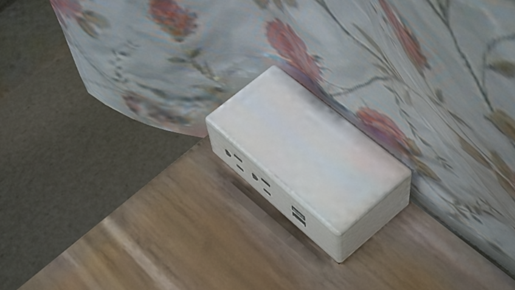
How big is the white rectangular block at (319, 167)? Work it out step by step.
Physical size ≈ 14.4 cm
Endpoints: (236, 93), (383, 225)
Size in pixels = √((383 − 236)² + (225 − 93)²) = 198 px
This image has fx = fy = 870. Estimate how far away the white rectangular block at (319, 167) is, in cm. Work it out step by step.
Distance = focal length × physical size / size in pixels = 870 × 14.4 / 198 = 63.3 cm
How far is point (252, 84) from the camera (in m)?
0.648
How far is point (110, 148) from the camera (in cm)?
178.4
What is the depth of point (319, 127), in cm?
61.9
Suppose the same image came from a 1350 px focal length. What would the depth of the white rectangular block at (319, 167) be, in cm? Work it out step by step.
Distance = focal length × physical size / size in pixels = 1350 × 14.4 / 198 = 98.2 cm
